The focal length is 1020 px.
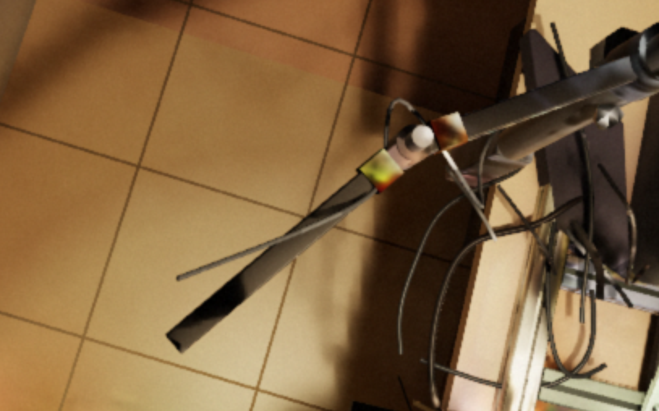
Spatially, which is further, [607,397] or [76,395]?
[76,395]

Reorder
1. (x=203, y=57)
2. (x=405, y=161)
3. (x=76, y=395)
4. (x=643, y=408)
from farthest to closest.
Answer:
(x=203, y=57) → (x=76, y=395) → (x=643, y=408) → (x=405, y=161)

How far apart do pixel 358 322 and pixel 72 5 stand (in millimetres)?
865

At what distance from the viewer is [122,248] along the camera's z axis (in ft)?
6.516

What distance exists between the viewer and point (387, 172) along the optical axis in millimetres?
767

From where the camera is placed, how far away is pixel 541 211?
4.179 ft

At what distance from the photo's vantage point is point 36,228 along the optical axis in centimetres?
196.5

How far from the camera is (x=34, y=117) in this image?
1.994m

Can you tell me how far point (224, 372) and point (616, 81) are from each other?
130.8 cm

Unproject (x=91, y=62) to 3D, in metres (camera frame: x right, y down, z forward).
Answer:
(-0.481, -0.290, 2.026)

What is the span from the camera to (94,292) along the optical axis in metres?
1.966

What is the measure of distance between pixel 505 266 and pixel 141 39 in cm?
104.9

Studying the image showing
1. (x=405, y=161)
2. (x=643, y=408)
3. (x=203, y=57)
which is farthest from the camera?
(x=203, y=57)

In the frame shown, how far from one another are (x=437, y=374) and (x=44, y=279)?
80.1 cm

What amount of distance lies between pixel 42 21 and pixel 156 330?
66.5cm

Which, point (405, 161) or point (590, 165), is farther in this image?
point (590, 165)

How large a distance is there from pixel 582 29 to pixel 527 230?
0.933 feet

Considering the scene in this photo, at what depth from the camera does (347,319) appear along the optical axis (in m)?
2.036

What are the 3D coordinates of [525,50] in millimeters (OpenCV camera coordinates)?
(247, -196, 1309)

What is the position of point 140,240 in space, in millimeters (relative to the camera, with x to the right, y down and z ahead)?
(-375, 69, 1993)

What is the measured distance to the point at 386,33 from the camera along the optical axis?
6.988 ft

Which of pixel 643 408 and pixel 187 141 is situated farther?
pixel 187 141

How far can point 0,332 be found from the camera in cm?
192.9
